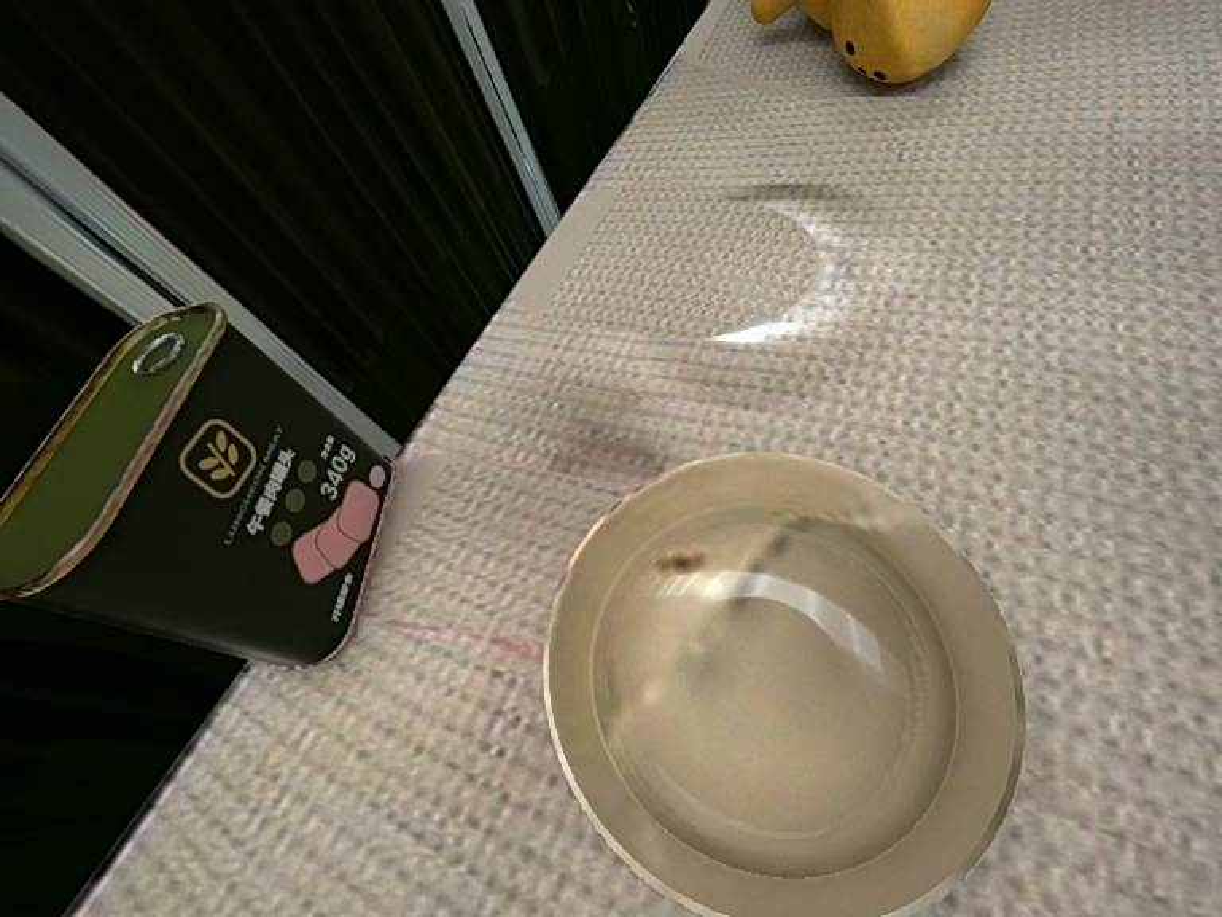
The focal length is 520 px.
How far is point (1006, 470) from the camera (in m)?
0.197
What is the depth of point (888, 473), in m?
0.208
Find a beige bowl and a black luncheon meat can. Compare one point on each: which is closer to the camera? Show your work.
Beige bowl: pixel (762, 769), depth ≈ 16.0 cm
Black luncheon meat can: pixel (253, 467), depth ≈ 19.8 cm
Depths: 16.0 < 19.8
Answer: beige bowl
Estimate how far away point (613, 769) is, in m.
0.144
